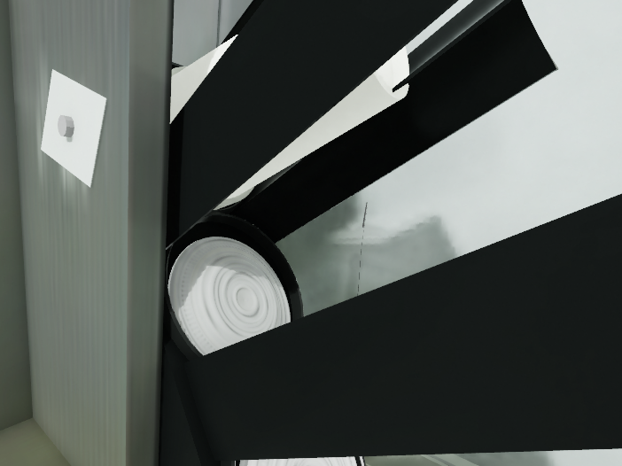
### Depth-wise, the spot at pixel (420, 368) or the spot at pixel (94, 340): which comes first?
the spot at pixel (420, 368)

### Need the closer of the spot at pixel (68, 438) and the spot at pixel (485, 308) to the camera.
the spot at pixel (485, 308)

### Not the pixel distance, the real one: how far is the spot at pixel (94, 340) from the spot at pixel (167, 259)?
5.6cm

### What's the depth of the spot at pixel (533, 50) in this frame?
17.3cm

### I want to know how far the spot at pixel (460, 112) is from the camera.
19.1cm

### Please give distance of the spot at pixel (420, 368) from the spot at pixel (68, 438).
22.1cm

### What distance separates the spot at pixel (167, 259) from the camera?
18.1cm

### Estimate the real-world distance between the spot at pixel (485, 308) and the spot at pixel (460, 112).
12.4cm

